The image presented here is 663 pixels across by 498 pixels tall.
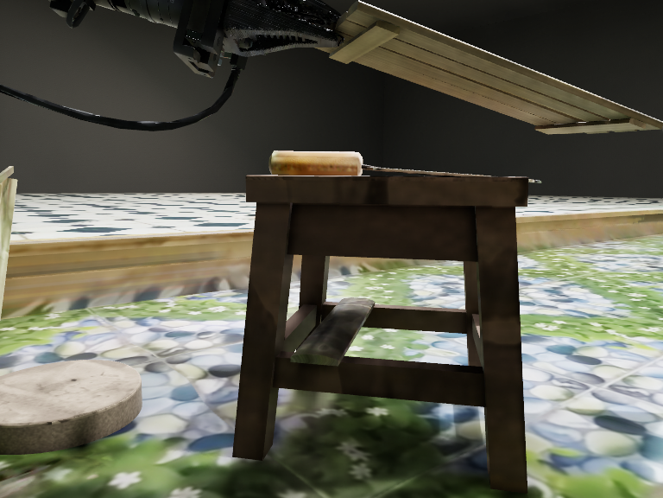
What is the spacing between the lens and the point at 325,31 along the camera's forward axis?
0.35m

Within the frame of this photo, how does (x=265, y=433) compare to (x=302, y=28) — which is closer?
(x=302, y=28)

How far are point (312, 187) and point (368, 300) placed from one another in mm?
273

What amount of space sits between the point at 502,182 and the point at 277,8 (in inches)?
8.66

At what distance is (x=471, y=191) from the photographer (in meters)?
0.42

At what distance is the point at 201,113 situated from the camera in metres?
0.42

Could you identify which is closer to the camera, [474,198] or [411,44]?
[411,44]

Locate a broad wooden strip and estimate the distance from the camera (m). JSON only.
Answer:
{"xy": [334, 342], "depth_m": 0.493}

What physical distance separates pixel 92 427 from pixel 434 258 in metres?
0.37

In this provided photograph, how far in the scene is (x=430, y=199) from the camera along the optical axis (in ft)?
1.40

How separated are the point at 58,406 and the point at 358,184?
14.84 inches

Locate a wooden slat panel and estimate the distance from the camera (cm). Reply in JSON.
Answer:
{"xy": [390, 31], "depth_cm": 31.3}

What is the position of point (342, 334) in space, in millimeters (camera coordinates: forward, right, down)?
(523, 11, 88)

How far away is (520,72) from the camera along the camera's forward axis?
34.0 centimetres

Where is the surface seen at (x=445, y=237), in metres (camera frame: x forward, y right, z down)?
(0.440, 0.098, -0.010)

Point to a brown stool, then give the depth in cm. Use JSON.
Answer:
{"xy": [375, 229], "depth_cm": 45.2}

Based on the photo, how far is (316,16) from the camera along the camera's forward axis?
35.7cm

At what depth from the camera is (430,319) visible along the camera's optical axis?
0.66 m

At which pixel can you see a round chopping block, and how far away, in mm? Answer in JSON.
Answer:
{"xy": [104, 396], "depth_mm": 540}

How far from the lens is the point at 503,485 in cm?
43.2

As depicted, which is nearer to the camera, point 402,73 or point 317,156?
point 402,73
